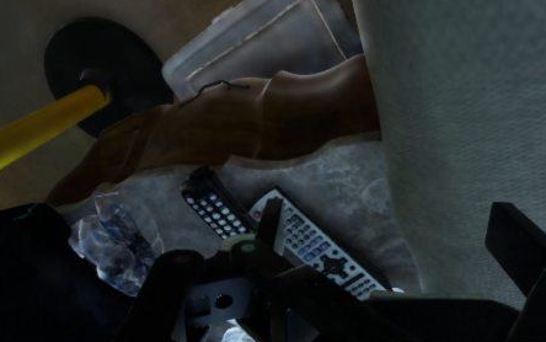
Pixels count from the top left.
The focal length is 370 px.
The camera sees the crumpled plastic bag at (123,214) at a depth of 429 millimetres.
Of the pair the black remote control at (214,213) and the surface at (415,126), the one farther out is the black remote control at (214,213).
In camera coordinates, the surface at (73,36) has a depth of 988 millimetres.
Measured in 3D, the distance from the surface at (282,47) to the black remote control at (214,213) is 447 millimetres.
